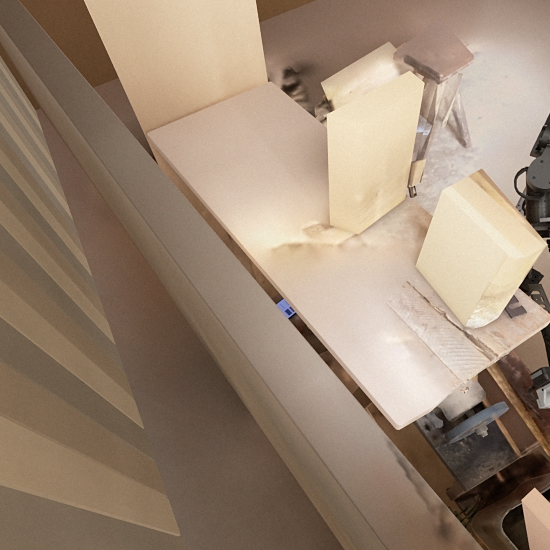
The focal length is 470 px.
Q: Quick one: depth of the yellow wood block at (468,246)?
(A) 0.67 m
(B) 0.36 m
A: A
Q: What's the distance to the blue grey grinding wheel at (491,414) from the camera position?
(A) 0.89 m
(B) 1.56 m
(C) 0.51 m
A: A
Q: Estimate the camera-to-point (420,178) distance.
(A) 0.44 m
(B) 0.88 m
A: B
